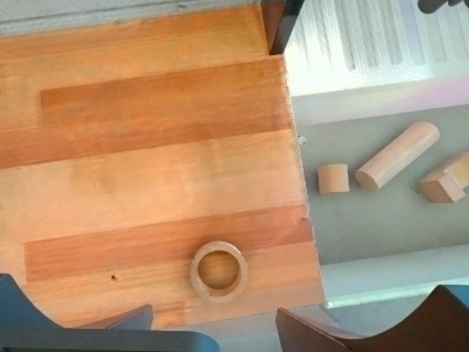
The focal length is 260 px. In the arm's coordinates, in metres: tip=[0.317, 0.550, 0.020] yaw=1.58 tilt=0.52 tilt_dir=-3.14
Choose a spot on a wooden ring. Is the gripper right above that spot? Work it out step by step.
Wooden ring: pixel (225, 295)
Where the gripper would land: (214, 287)
Error right in the image ≈ 0.008 m
Error up in the image ≈ -0.001 m
Image right, in the arm's axes = (cos(yaw), sin(yaw)) = (cos(1.58), sin(1.58)) = (-0.009, 1.000)
Image up, in the arm's axes = (-sin(yaw), cos(yaw)) = (-1.000, -0.009)
Move = error right * image right + error up * image up = 0.008 * (-0.009, 1.000) + (-0.001) * (-1.000, -0.009) = (0.001, 0.008) m
Target = tip + move = (0.317, 0.550) + (0.001, 0.008) = (0.318, 0.558) m
Distance to move = sqrt(0.001^2 + 0.008^2) = 0.008 m
Lined up (within 0.02 m)? 0.008 < 0.02, so yes
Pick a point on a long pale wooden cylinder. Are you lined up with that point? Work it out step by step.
Long pale wooden cylinder: pixel (393, 155)
Where the gripper would land: (214, 287)
Error right in the image ≈ 0.186 m
Error up in the image ≈ 0.119 m
Image right, in the arm's axes = (cos(yaw), sin(yaw)) = (cos(1.58), sin(1.58)) = (-0.009, 1.000)
Image up, in the arm's axes = (-sin(yaw), cos(yaw)) = (-1.000, -0.009)
Move = error right * image right + error up * image up = 0.186 * (-0.009, 1.000) + 0.119 * (-1.000, -0.009) = (-0.121, 0.185) m
Target = tip + move = (0.317, 0.550) + (-0.121, 0.185) = (0.196, 0.735) m
Distance to move = sqrt((-0.121)^2 + 0.185^2) = 0.221 m
Lined up (within 0.02 m)? 0.221 >= 0.02, so no
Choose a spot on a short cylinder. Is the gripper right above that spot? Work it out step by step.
Short cylinder: pixel (329, 174)
Where the gripper would land: (214, 287)
Error right in the image ≈ 0.119 m
Error up in the image ≈ 0.097 m
Image right, in the arm's axes = (cos(yaw), sin(yaw)) = (cos(1.58), sin(1.58)) = (-0.009, 1.000)
Image up, in the arm's axes = (-sin(yaw), cos(yaw)) = (-1.000, -0.009)
Move = error right * image right + error up * image up = 0.119 * (-0.009, 1.000) + 0.097 * (-1.000, -0.009) = (-0.098, 0.118) m
Target = tip + move = (0.317, 0.550) + (-0.098, 0.118) = (0.219, 0.668) m
Distance to move = sqrt((-0.098)^2 + 0.118^2) = 0.153 m
Lined up (within 0.02 m)? 0.153 >= 0.02, so no
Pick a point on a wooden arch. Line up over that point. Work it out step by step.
Wooden arch: pixel (446, 174)
Where the gripper would land: (214, 287)
Error right in the image ≈ 0.238 m
Error up in the image ≈ 0.099 m
Image right, in the arm's axes = (cos(yaw), sin(yaw)) = (cos(1.58), sin(1.58)) = (-0.009, 1.000)
Image up, in the arm's axes = (-sin(yaw), cos(yaw)) = (-1.000, -0.009)
Move = error right * image right + error up * image up = 0.238 * (-0.009, 1.000) + 0.099 * (-1.000, -0.009) = (-0.101, 0.237) m
Target = tip + move = (0.317, 0.550) + (-0.101, 0.237) = (0.216, 0.787) m
Distance to move = sqrt((-0.101)^2 + 0.237^2) = 0.258 m
Lined up before the move (within 0.02 m)? 0.258 >= 0.02, so no
